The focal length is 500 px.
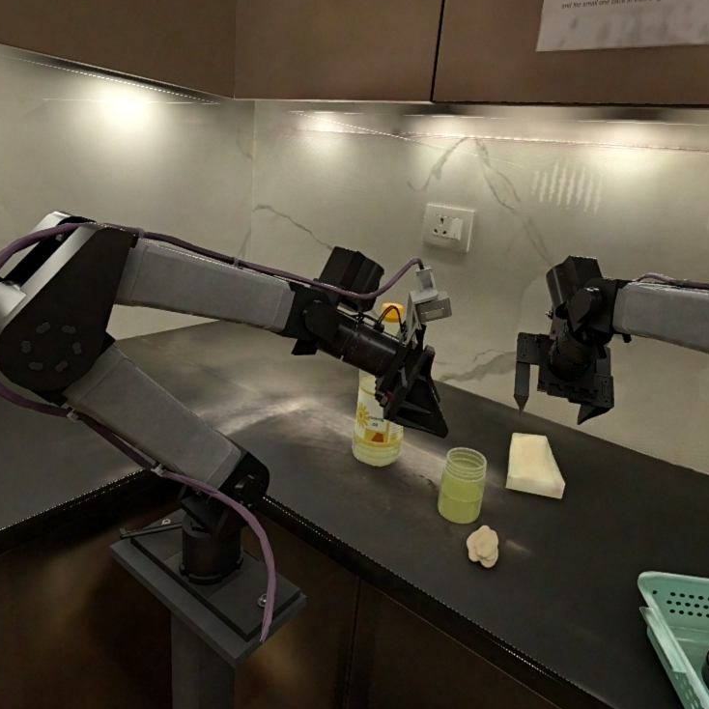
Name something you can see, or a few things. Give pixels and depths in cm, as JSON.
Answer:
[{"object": "white wall socket", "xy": [444, 230], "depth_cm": 108.2}, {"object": "small yellow-green bottle", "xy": [458, 509], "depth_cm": 69.6}]

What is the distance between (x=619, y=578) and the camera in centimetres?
63.0

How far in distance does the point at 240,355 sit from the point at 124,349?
0.877ft

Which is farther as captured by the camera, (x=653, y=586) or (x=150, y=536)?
(x=150, y=536)

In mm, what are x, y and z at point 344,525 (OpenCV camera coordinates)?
(-11, 231, 690)

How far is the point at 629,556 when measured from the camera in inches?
26.28

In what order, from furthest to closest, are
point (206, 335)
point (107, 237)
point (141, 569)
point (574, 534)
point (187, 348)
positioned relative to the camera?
point (206, 335) → point (187, 348) → point (574, 534) → point (141, 569) → point (107, 237)

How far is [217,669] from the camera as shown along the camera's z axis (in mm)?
627

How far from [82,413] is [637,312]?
1.693 ft

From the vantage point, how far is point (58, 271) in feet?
1.128

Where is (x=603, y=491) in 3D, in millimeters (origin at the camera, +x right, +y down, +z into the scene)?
(414, 226, 809)

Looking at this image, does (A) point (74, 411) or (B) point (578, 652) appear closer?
(A) point (74, 411)

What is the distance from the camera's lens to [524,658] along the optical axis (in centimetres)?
52.0

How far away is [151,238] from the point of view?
423 mm

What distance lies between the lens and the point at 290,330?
20.81 inches

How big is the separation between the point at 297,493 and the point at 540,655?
375 mm

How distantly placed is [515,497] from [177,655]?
1.645 feet

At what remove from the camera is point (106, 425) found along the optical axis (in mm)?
432
